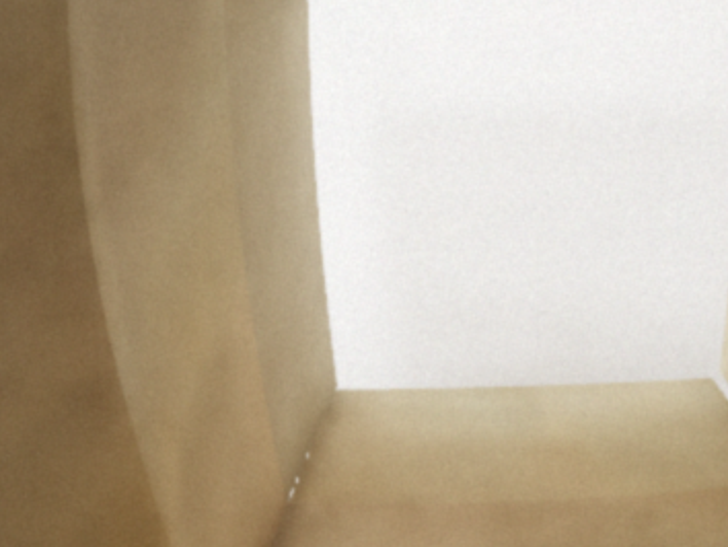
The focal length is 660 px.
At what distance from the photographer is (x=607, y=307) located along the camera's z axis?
0.377 m

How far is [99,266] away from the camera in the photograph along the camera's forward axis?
0.423 feet

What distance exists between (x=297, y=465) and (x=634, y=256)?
0.232 metres

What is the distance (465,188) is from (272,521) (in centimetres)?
21.9

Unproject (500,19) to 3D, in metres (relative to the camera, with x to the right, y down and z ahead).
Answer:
(0.070, -0.139, 0.339)

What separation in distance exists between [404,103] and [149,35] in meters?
0.230

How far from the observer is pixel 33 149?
0.364ft

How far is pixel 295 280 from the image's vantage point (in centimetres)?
26.9

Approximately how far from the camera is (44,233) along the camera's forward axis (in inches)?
4.53

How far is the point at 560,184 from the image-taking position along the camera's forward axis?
36.0 centimetres

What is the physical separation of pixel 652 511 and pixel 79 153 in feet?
0.685

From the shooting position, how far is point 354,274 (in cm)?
39.4

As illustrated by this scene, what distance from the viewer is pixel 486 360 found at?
399 mm

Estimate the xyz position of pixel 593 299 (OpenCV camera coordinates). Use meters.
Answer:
(0.136, 0.015, 0.377)

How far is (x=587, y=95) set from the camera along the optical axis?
34.3 cm

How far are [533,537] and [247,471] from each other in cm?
9.7

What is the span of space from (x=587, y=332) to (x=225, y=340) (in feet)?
0.848

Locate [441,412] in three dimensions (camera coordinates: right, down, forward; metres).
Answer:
(0.035, 0.064, 0.300)
